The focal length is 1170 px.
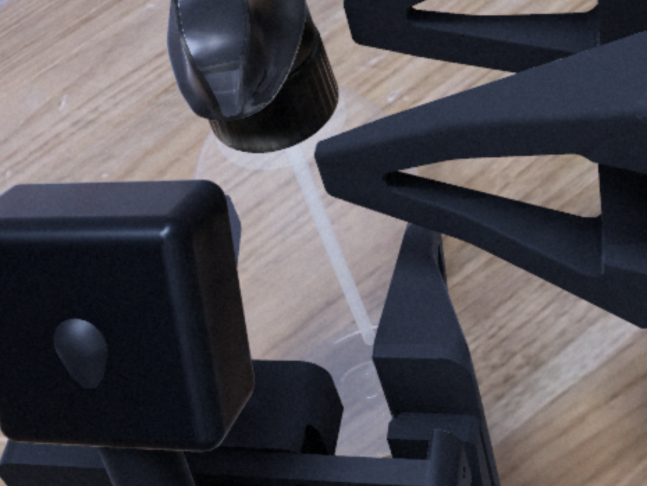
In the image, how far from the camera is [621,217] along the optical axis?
23.5cm

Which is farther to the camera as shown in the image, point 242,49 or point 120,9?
point 120,9

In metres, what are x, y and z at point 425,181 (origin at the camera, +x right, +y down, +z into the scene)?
(0.022, -0.013, 0.253)

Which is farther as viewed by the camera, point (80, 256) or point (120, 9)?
point (120, 9)

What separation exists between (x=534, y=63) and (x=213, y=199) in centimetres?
12.7

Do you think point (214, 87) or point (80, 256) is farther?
point (214, 87)

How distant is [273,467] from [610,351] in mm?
161

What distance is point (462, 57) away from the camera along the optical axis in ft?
0.952

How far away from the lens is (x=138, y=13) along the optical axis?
1.764 ft

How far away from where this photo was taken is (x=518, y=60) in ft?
0.950

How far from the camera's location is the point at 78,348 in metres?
0.188

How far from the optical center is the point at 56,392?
0.195 metres

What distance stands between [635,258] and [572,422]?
126 millimetres

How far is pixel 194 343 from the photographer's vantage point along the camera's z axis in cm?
18.5

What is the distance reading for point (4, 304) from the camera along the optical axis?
0.190 m

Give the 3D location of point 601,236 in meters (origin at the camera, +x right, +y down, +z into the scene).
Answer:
(0.059, -0.002, 0.248)

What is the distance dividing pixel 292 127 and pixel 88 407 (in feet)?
0.320
